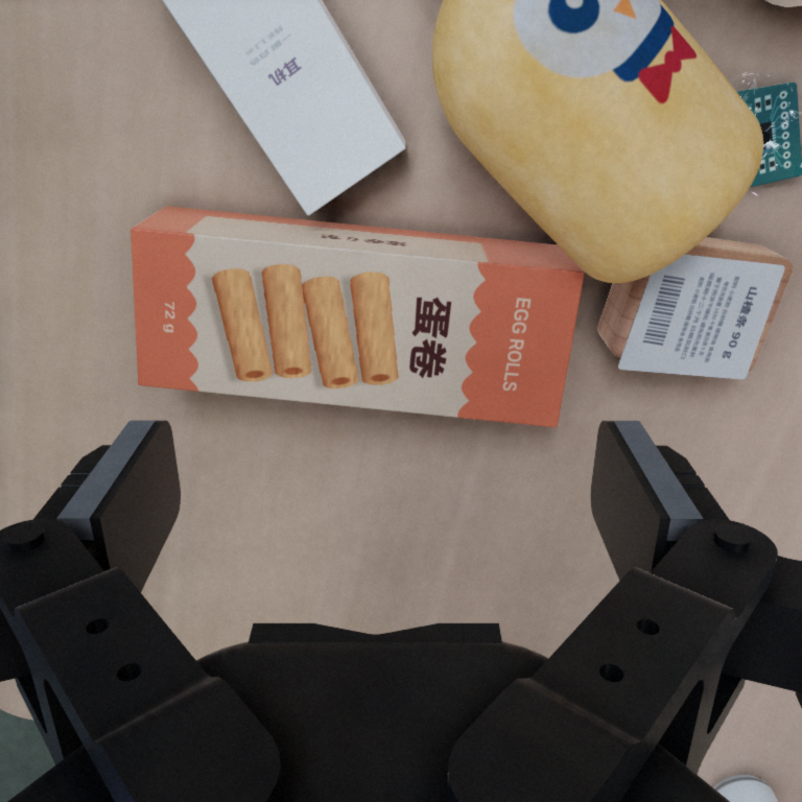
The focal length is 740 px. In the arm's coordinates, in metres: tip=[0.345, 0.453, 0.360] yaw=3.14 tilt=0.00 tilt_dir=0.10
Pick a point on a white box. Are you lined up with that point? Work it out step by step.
White box: at (339, 133)
Going straight down, the gripper lands at: (397, 207)
Error right in the picture ≈ -0.027 m
Error up in the picture ≈ 0.041 m
Picture right, in the arm's axes = (cos(yaw), sin(yaw)) = (cos(3.14), sin(3.14)) = (-1.000, 0.002)
Picture up, in the arm's axes = (-sin(yaw), cos(yaw)) = (-0.002, -1.000)
Move = error right * picture right + error up * picture up = -0.027 * (-1.000, 0.002) + 0.041 * (-0.002, -1.000) = (0.027, -0.041) m
New position = tip + move = (0.345, 0.453) + (0.027, -0.041) = (0.372, 0.412) m
Distance to move = sqrt(0.027^2 + (-0.041)^2) = 0.049 m
Lined up (within 0.02 m)? 0.049 >= 0.02, so no
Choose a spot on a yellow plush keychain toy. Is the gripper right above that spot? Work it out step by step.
Yellow plush keychain toy: at (662, 143)
Going straight down, the gripper lands at: (397, 207)
Error right in the picture ≈ 0.108 m
Error up in the picture ≈ 0.043 m
Picture right, in the arm's axes = (cos(yaw), sin(yaw)) = (cos(3.14), sin(3.14)) = (-1.000, 0.002)
Picture up, in the arm's axes = (-sin(yaw), cos(yaw)) = (-0.002, -1.000)
Move = error right * picture right + error up * picture up = 0.108 * (-1.000, 0.002) + 0.043 * (-0.002, -1.000) = (-0.108, -0.043) m
New position = tip + move = (0.345, 0.453) + (-0.108, -0.043) = (0.237, 0.410) m
Distance to move = sqrt((-0.108)^2 + (-0.043)^2) = 0.116 m
Lined up (within 0.02 m)? 0.116 >= 0.02, so no
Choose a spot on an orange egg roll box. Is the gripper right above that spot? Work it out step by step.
Orange egg roll box: at (296, 340)
Going straight down, the gripper lands at: (397, 207)
Error right in the picture ≈ -0.051 m
Error up in the picture ≈ -0.056 m
Picture right, in the arm's axes = (cos(yaw), sin(yaw)) = (cos(3.14), sin(3.14)) = (-1.000, 0.002)
Picture up, in the arm's axes = (-sin(yaw), cos(yaw)) = (-0.002, -1.000)
Move = error right * picture right + error up * picture up = -0.051 * (-1.000, 0.002) + (-0.056) * (-0.002, -1.000) = (0.051, 0.056) m
New position = tip + move = (0.345, 0.453) + (0.051, 0.056) = (0.396, 0.509) m
Distance to move = sqrt(0.051^2 + 0.056^2) = 0.076 m
Lined up (within 0.02 m)? 0.076 >= 0.02, so no
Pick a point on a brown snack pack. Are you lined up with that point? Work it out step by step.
Brown snack pack: at (702, 336)
Going straight down, the gripper lands at: (397, 207)
Error right in the picture ≈ 0.161 m
Error up in the picture ≈ -0.060 m
Picture right, in the arm's axes = (cos(yaw), sin(yaw)) = (cos(3.14), sin(3.14)) = (-1.000, 0.002)
Picture up, in the arm's axes = (-sin(yaw), cos(yaw)) = (-0.002, -1.000)
Move = error right * picture right + error up * picture up = 0.161 * (-1.000, 0.002) + (-0.060) * (-0.002, -1.000) = (-0.161, 0.060) m
New position = tip + move = (0.345, 0.453) + (-0.161, 0.060) = (0.184, 0.513) m
Distance to move = sqrt((-0.161)^2 + 0.060^2) = 0.172 m
Lined up (within 0.02 m)? 0.172 >= 0.02, so no
